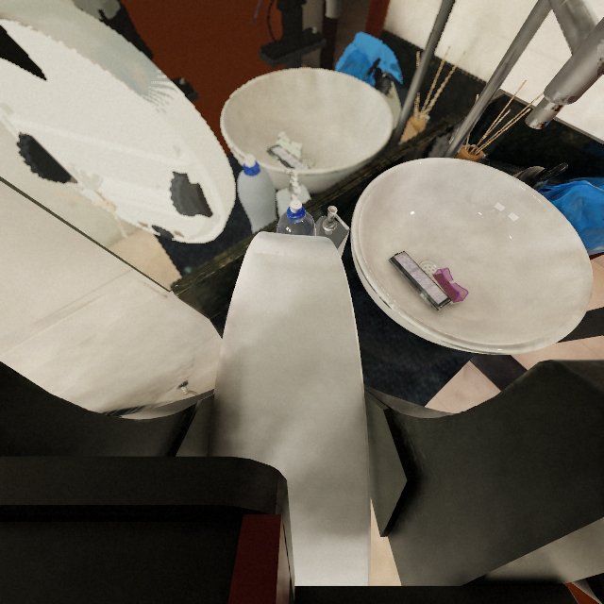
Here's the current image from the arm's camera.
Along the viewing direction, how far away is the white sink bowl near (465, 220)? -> About 510 mm.
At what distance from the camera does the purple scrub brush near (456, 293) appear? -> About 452 mm.
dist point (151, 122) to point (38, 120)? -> About 71 mm.
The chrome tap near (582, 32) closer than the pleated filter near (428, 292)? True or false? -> True.
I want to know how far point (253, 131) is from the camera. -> About 244 mm.
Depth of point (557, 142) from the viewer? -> About 528 mm.
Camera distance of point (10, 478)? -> About 16 mm.
